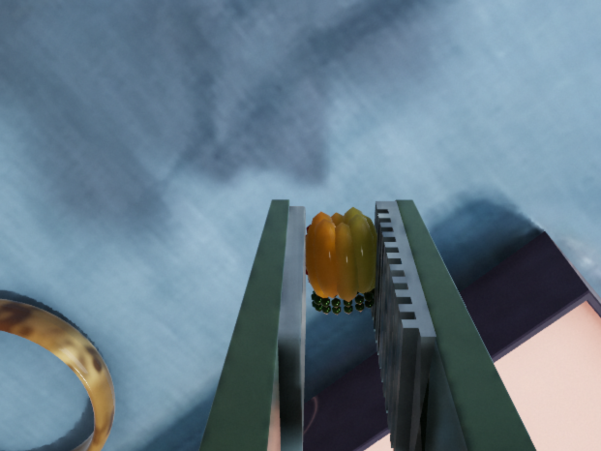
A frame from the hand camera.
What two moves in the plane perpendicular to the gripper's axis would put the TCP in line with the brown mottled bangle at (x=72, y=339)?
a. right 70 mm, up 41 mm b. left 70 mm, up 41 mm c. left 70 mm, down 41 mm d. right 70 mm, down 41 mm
c.
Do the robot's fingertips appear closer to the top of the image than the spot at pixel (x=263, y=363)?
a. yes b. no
a.
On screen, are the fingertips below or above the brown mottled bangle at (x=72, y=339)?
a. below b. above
b.
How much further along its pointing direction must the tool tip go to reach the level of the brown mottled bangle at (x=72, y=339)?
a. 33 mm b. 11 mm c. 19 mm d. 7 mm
a.
